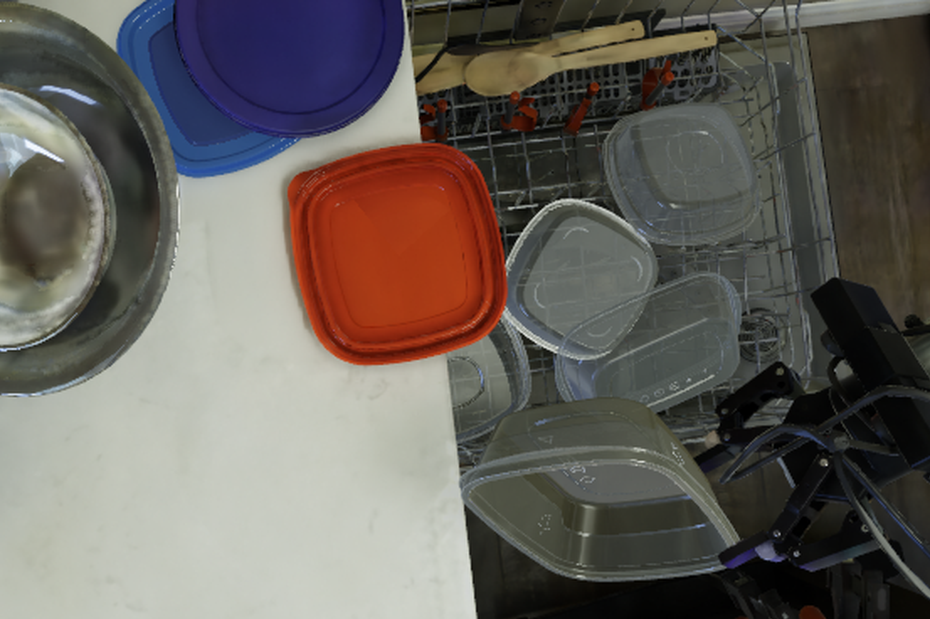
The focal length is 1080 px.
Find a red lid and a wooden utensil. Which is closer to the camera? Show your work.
Red lid: at (419, 243), depth ≈ 89.9 cm
Wooden utensil: at (490, 76), depth ≈ 127.7 cm
Depths: 89.9 < 127.7
Answer: red lid
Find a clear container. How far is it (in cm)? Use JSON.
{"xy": [626, 510], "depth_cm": 83.9}
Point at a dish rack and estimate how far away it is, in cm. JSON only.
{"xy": [512, 219], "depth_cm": 132.7}
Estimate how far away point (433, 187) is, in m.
0.900
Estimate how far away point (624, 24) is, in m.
1.296
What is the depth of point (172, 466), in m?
0.899
